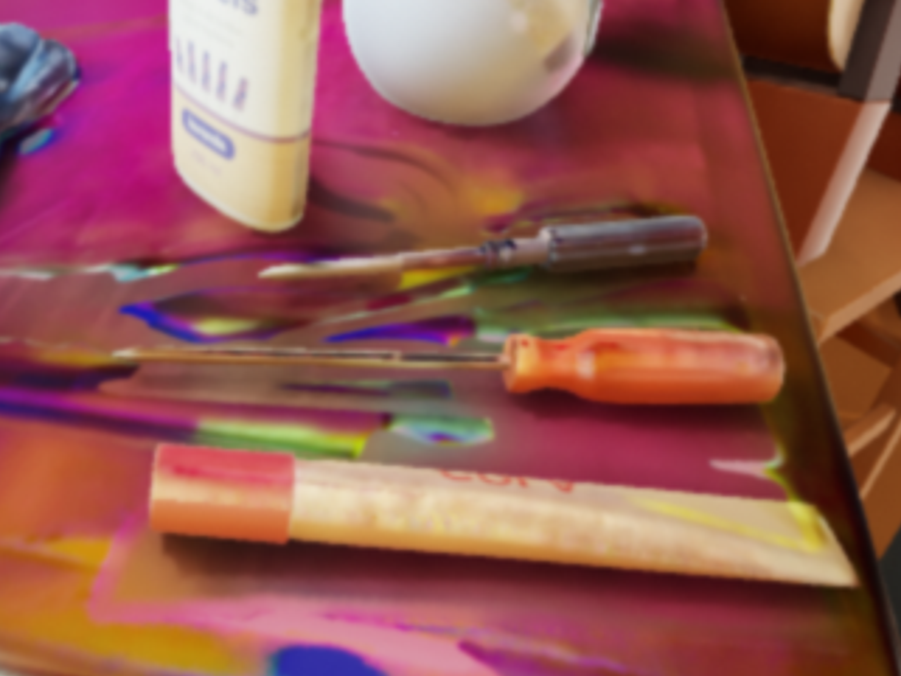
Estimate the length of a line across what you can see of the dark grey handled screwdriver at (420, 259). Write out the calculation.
Actual span ≈ 15.3 cm
Endpoints: (261, 272), (707, 236)
Span in pixels = √((707 − 261)² + (272 − 236)²) = 447 px
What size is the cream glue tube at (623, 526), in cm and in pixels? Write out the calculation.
Actual span ≈ 14.0 cm
Endpoints: (295, 499), (838, 545)
Span in pixels = √((838 − 295)² + (545 − 499)²) = 545 px
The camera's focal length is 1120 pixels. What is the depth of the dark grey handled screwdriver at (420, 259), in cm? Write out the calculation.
Distance from the camera = focal length × actual span / span in pixels = 1120 × 15.3 / 447 = 38.3 cm
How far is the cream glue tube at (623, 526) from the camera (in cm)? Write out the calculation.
Distance from the camera = focal length × actual span / span in pixels = 1120 × 14.0 / 545 = 28.8 cm
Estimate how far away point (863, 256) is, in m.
0.951
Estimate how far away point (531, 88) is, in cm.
43.5
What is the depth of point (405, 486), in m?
0.273
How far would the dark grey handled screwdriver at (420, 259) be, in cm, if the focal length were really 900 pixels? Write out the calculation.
Distance from the camera = focal length × actual span / span in pixels = 900 × 15.3 / 447 = 30.8 cm
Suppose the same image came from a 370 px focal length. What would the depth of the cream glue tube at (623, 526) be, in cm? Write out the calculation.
Distance from the camera = focal length × actual span / span in pixels = 370 × 14.0 / 545 = 9.5 cm
